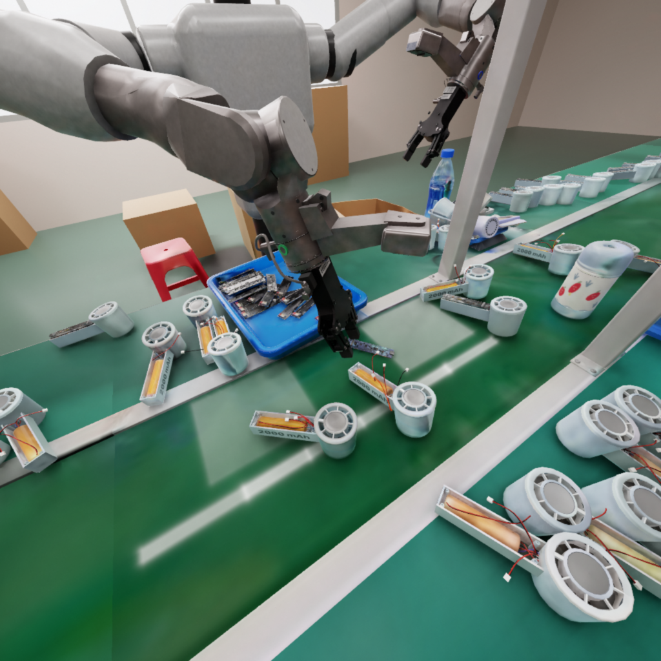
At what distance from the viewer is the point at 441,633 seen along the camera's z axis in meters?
0.253

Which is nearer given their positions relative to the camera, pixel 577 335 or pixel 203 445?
pixel 203 445

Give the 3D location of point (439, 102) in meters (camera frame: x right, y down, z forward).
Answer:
(0.240, -0.504, 0.594)

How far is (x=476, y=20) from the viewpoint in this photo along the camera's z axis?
0.517 meters

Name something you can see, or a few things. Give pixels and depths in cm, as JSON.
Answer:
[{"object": "grey post", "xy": [505, 84], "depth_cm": 42.2}, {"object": "fan", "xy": [415, 411], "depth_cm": 35.4}]

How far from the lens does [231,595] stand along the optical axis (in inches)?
11.24

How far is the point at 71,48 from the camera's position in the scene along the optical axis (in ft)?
0.803

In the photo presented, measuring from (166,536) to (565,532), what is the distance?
17.03 inches

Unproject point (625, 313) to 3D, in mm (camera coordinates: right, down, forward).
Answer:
(440, -25, 401)

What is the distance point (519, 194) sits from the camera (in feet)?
2.963

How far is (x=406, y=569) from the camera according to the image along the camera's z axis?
11.32 inches

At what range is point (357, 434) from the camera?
40.4cm

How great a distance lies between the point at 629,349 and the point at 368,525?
54.9 cm

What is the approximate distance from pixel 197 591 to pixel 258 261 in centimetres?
63.8

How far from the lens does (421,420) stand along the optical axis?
1.175 feet

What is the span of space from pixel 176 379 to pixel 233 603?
34.4 centimetres

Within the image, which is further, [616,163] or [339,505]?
[616,163]

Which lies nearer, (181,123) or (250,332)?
(181,123)
